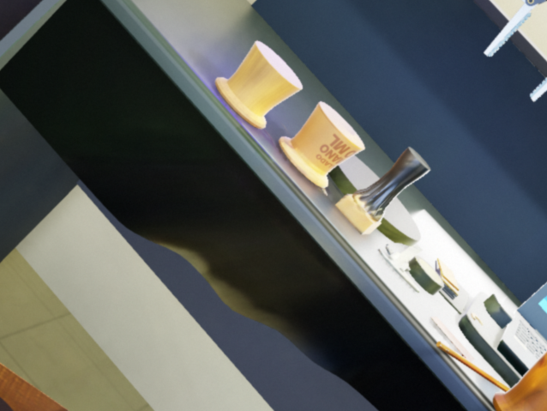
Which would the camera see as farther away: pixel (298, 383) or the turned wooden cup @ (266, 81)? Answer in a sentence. Between pixel (298, 383) and the turned wooden cup @ (266, 81), the one lying at greater depth is pixel (298, 383).
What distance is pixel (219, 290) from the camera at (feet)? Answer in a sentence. From the look of it, pixel (219, 290) is 5.5 feet from the camera.
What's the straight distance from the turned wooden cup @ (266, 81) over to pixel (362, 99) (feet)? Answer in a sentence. From the turned wooden cup @ (266, 81) to pixel (362, 99) it is 2.2 feet.
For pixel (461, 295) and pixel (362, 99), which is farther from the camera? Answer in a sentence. Of pixel (461, 295) and pixel (362, 99), the one sitting further away is pixel (362, 99).
